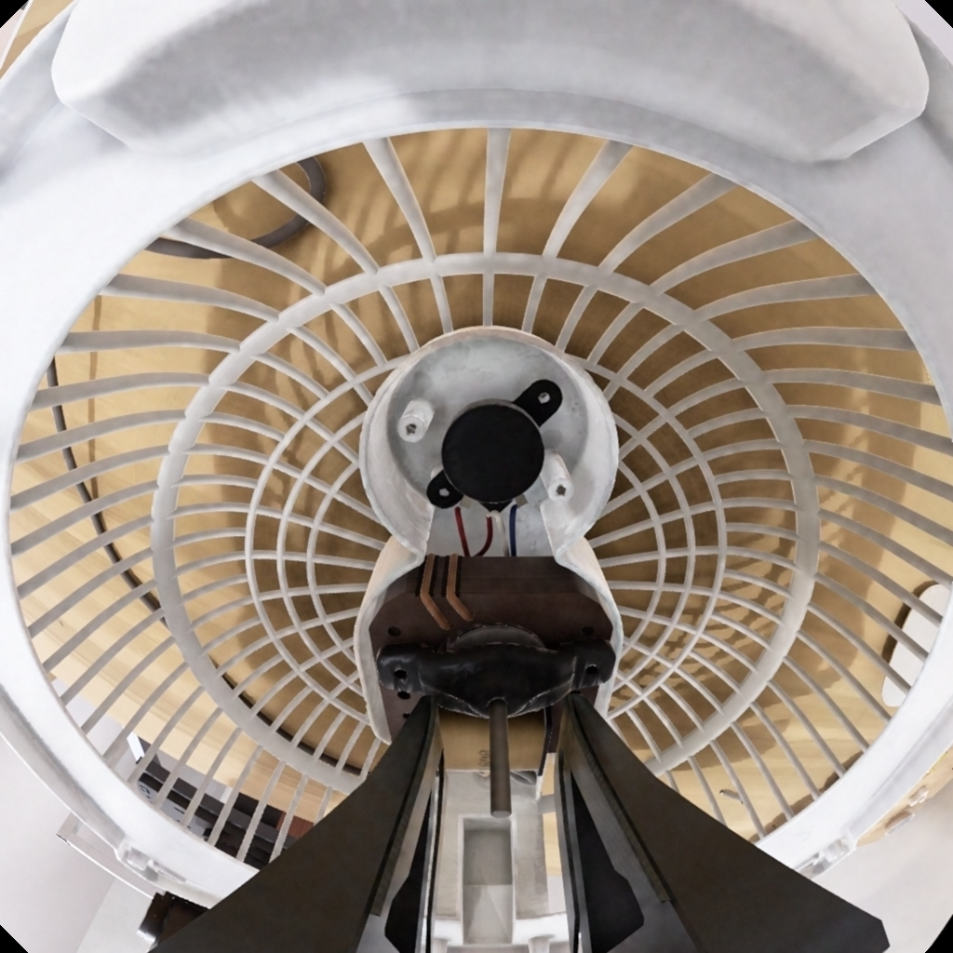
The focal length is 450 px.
The spot at pixel (625, 698) lies to the gripper's right.
To bring the fingertips to the spot at pixel (273, 821), the gripper must move 18 centimeters to the left, 28 centimeters down and 9 centimeters forward.
The straight-line distance between the gripper tips and the black disc is 6 centimeters.
Depth aside, aligning with the spot at pixel (496, 516) needs a move of 0 centimeters to the left and 4 centimeters up.
The spot at pixel (496, 516) lies at roughly 11 centimeters from the camera.
Measured from the camera, the spot at pixel (625, 698) is 16 centimeters away.
